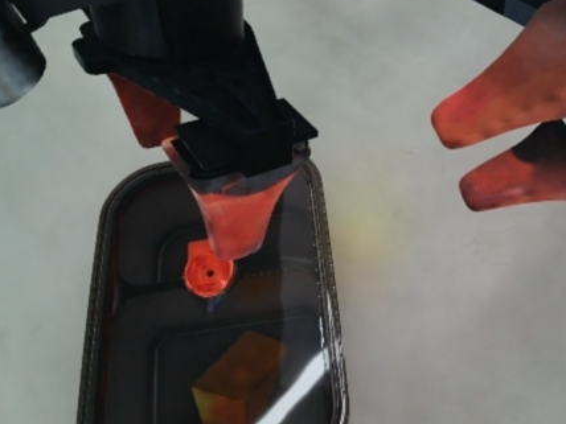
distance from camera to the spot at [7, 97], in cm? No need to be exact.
19 cm
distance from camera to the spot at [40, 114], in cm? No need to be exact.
58 cm
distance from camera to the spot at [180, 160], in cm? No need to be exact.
22 cm
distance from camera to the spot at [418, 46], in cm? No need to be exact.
53 cm
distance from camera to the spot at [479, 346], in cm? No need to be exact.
38 cm
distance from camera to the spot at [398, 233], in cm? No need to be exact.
43 cm
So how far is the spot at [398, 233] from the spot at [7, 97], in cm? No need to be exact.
30 cm
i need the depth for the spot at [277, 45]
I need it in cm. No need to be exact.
56 cm
